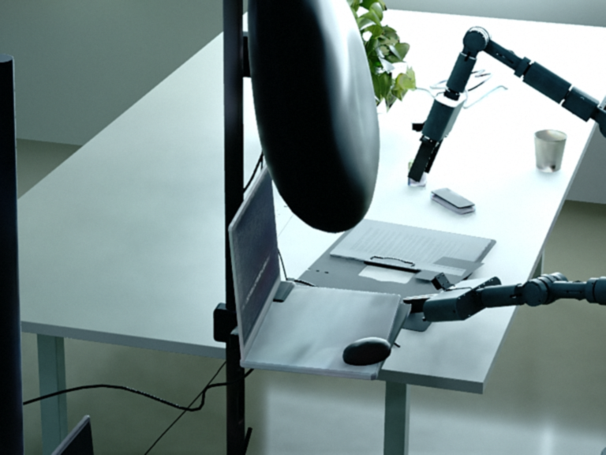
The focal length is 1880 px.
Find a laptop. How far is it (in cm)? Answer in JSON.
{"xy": [345, 319], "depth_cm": 345.7}
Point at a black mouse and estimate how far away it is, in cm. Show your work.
Location: (363, 357)
Edges: (343, 351), (391, 351)
Size in pixels = 391 - 343 = 48 px
True size: about 8.6 cm
Distance from the camera = focal length * true size / size in pixels = 1880 * 8.6 / 48 = 336.8 cm
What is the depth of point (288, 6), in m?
3.097
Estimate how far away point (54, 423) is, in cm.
412.3
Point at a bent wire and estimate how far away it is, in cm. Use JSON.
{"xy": [482, 71], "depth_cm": 520.8}
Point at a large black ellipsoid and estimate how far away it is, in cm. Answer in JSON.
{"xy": [329, 133], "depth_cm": 308.4}
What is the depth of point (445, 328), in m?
3.740
